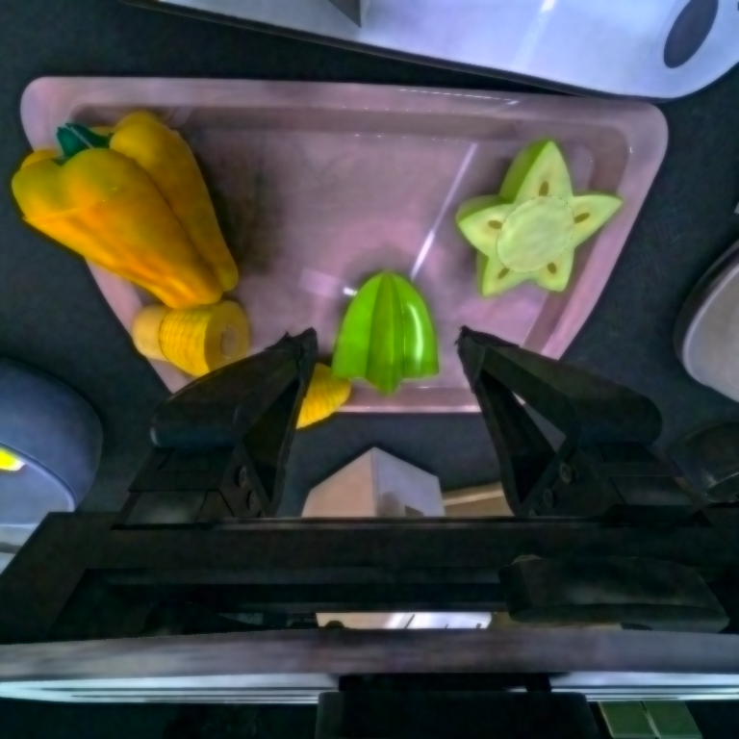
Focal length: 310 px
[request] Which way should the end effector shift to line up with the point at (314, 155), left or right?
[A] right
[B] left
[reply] B
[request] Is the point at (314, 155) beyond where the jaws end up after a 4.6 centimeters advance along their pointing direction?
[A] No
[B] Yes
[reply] A
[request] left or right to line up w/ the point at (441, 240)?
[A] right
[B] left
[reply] A
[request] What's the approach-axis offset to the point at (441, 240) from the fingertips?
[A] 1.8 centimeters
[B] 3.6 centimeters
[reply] A
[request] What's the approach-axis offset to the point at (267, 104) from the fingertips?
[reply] 0.8 centimeters
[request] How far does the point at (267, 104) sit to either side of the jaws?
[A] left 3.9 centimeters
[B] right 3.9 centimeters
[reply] A
